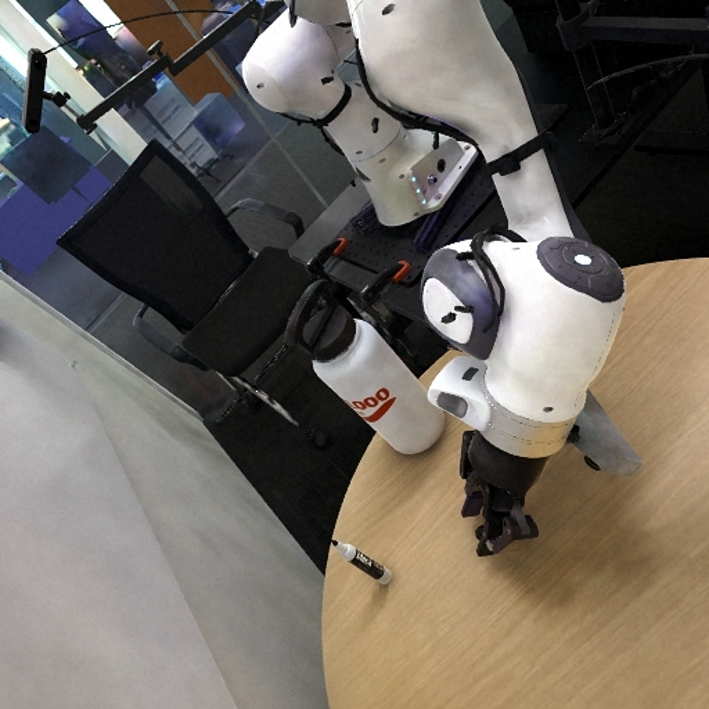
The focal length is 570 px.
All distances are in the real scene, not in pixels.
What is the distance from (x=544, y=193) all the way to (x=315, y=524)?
1398 mm

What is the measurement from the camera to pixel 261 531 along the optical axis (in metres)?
1.468

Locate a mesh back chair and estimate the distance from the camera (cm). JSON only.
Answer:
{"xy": [215, 291], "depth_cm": 207.3}

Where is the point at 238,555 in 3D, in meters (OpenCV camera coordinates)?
(-0.229, 0.400, 1.126)

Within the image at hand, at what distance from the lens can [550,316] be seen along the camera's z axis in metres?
0.420

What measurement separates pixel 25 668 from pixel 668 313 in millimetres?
743

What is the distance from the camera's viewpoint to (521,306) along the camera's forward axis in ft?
1.438

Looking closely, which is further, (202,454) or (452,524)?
(202,454)

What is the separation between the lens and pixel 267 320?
177.0 cm

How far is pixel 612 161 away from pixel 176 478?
106.8 cm

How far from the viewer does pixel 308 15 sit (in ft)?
2.460

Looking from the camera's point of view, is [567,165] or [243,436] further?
[243,436]

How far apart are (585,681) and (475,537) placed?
18.2 cm

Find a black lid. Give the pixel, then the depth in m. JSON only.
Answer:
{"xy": [335, 324], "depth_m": 0.661}

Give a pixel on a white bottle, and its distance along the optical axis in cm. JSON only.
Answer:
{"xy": [413, 418], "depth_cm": 74.2}

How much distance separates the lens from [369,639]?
66.9 centimetres

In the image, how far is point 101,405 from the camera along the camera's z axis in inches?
52.76

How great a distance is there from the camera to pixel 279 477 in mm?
1935

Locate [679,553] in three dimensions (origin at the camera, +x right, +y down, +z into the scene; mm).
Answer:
(313, 191, 546)

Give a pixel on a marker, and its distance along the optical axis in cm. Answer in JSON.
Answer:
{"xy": [384, 576], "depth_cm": 68.9}

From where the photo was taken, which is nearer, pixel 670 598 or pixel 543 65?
pixel 670 598
